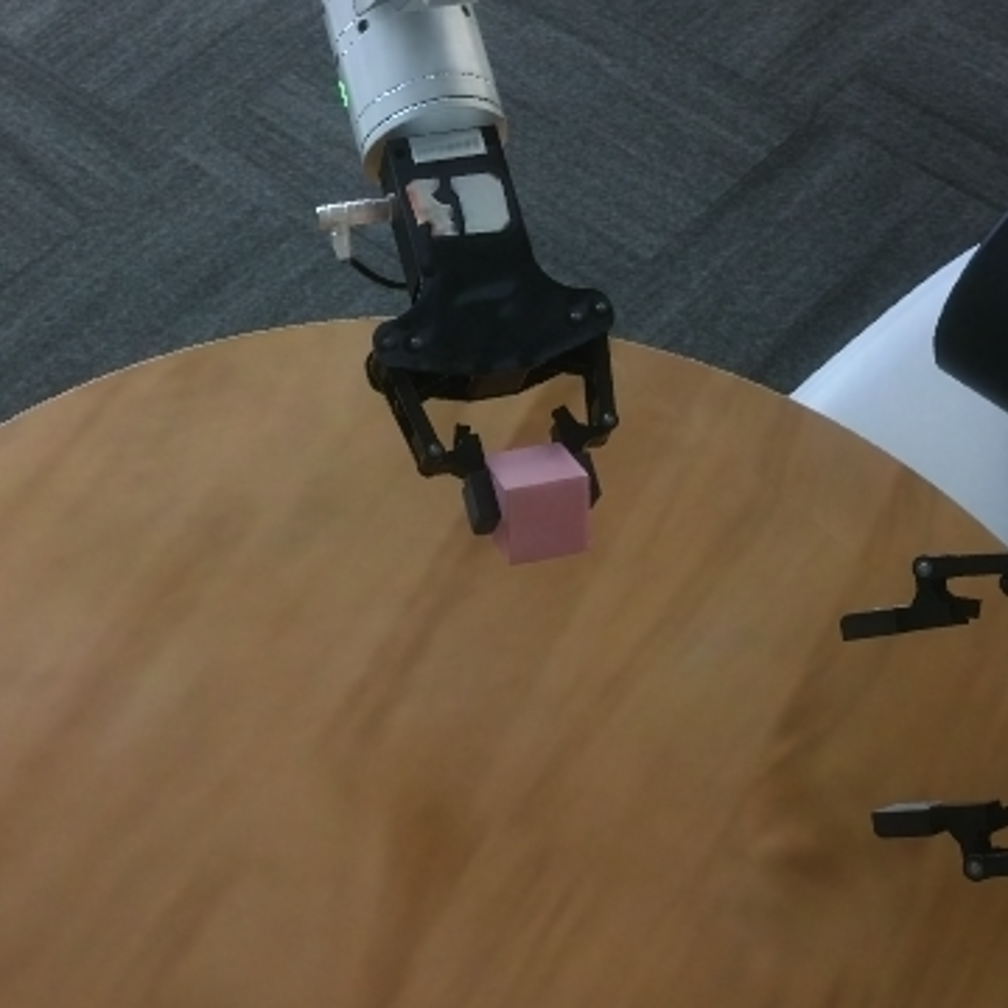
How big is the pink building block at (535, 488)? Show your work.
True size ≈ 4.1 cm
Endpoints: (529, 448), (547, 559)
Size in pixels = √((547 − 529)² + (559 − 448)²) = 112 px
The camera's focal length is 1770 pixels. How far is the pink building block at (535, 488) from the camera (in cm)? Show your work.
Distance = focal length × true size ÷ size in pixels = 1770 × 4.1 ÷ 112 = 64.8 cm
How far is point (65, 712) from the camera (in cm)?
69.9
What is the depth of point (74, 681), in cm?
70.7
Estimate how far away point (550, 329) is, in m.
0.637
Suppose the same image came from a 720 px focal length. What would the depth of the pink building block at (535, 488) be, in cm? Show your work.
Distance = focal length × true size ÷ size in pixels = 720 × 4.1 ÷ 112 = 26.4 cm
